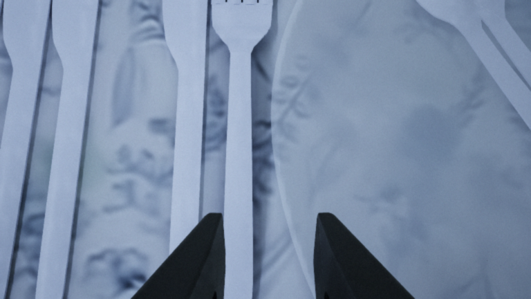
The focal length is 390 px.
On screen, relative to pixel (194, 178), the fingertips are lower.
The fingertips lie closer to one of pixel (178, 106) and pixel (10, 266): pixel (178, 106).
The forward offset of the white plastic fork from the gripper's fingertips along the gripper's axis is 101 millimeters.
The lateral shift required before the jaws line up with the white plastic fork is 13 millimeters to the left.
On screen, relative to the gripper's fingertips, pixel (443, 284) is lower.
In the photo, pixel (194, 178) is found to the left of the gripper.
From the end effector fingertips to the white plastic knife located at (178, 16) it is 117 millimeters.
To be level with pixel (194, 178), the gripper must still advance 60 millimeters.
